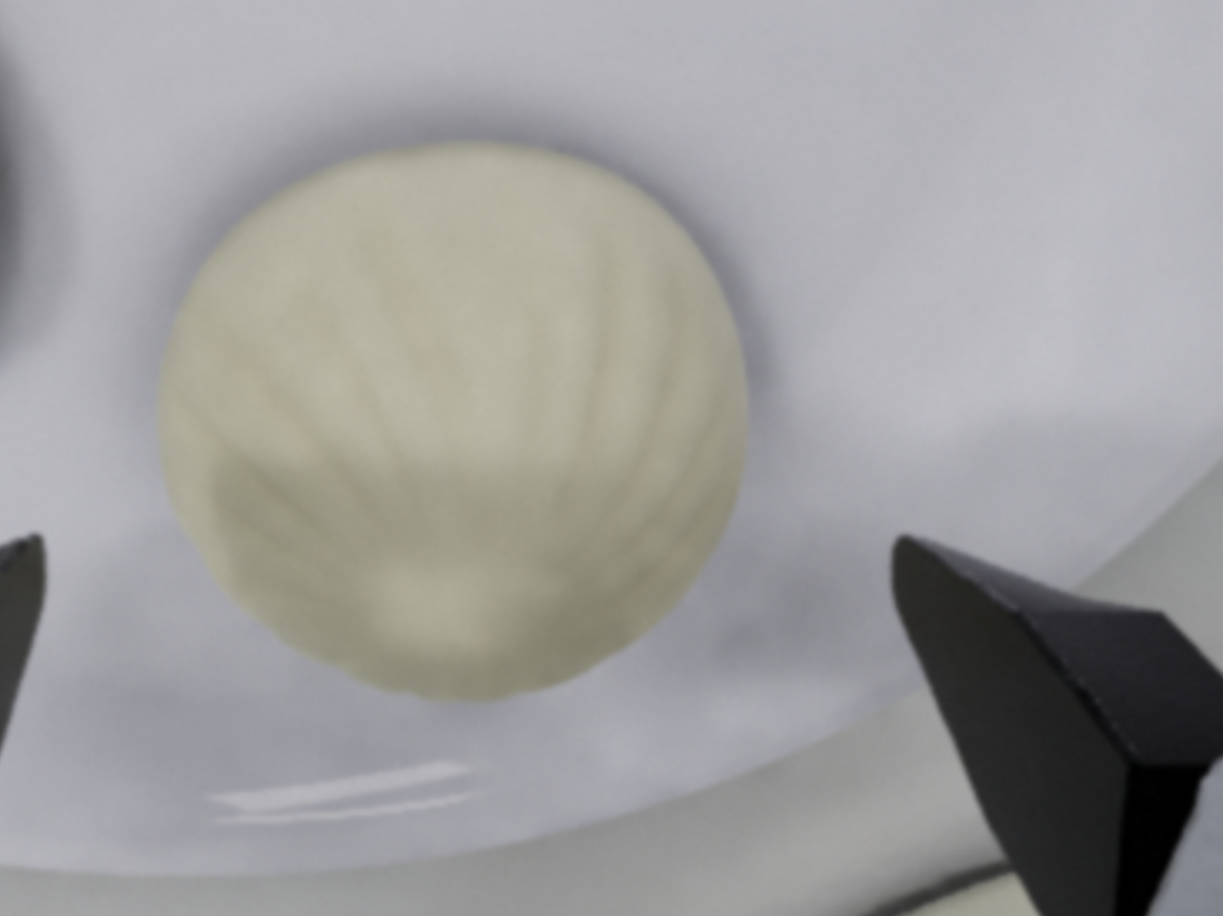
[request] Let's figure out how wide the white steamed baozi near (x=422, y=322) is.
[reply] 74 mm, roughly.
[request] Let me know the depth of the white steamed baozi near (x=422, y=322).
[reply] It's 208 mm away.
